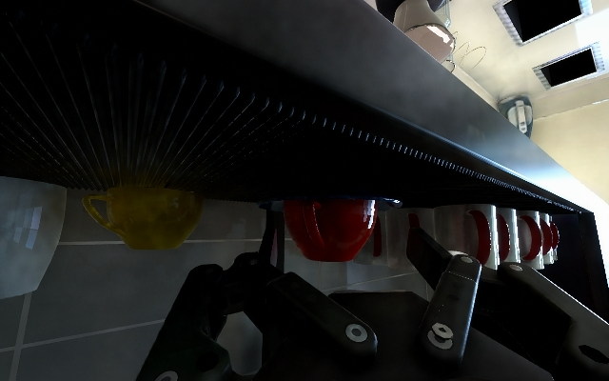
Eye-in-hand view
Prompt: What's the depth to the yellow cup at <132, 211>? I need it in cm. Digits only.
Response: 22.9

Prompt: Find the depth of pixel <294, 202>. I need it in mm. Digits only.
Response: 218

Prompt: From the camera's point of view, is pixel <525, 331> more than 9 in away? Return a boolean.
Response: False

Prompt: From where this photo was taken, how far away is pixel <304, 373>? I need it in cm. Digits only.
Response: 6.5

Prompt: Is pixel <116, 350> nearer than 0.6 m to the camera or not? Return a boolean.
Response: True

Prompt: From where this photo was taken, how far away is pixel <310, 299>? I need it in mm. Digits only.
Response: 83

